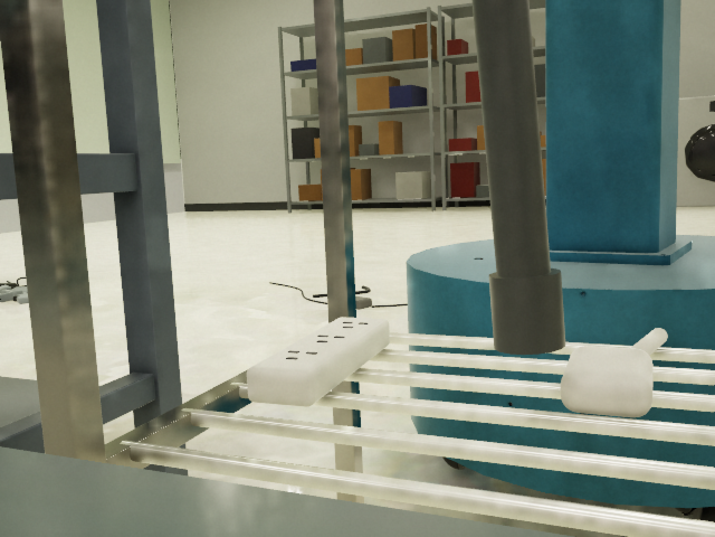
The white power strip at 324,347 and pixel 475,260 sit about 0.430 m from each other.
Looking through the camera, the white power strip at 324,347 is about 0.583 m away.
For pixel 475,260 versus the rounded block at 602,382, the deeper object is pixel 475,260.
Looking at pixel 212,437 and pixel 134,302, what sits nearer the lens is pixel 134,302.
